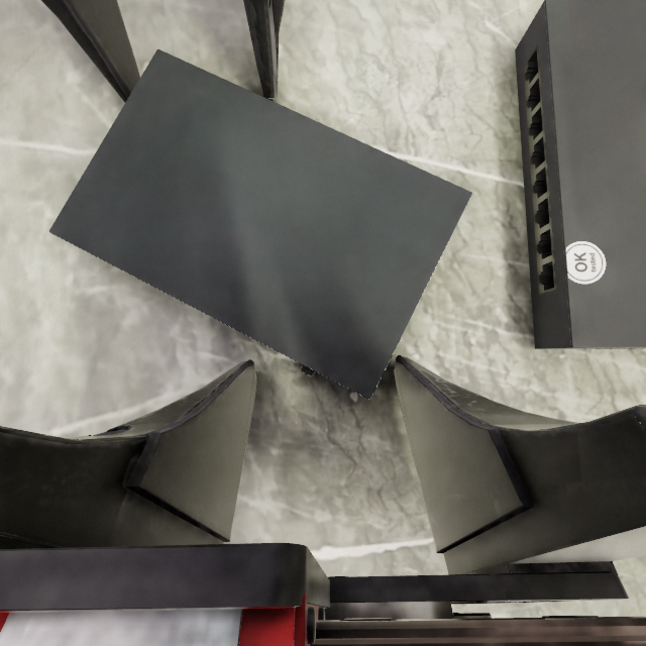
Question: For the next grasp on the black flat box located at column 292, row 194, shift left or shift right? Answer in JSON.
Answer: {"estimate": "left"}

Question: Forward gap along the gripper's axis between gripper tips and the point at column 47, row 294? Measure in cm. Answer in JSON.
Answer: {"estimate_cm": 4.0}

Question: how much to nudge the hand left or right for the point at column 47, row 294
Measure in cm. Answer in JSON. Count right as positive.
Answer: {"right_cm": -14.2}

